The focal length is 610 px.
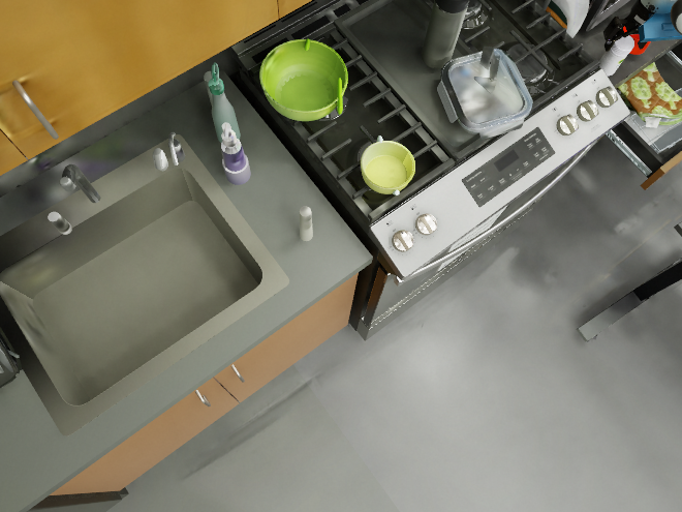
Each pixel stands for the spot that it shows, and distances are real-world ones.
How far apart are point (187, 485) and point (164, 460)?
0.372ft

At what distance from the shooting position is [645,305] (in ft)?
7.597

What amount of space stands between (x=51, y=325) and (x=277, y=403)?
86.5 cm

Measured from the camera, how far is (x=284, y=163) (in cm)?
151.1

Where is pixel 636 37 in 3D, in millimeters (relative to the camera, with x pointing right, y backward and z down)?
(814, -1674, -601)

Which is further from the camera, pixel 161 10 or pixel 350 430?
pixel 350 430

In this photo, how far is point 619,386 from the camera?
2.207 meters

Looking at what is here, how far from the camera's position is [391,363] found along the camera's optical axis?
7.234 ft

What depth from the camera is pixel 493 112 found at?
1.401 metres

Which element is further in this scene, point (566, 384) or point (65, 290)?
point (566, 384)

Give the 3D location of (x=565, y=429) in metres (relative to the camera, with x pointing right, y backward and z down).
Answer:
(0.796, -2.148, 0.615)

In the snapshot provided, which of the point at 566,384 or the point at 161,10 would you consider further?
the point at 566,384

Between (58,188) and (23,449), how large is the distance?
0.587 meters

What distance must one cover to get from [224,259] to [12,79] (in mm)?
837

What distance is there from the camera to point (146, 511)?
2.012m

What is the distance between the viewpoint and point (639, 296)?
7.327ft

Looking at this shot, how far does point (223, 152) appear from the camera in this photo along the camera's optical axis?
1368mm
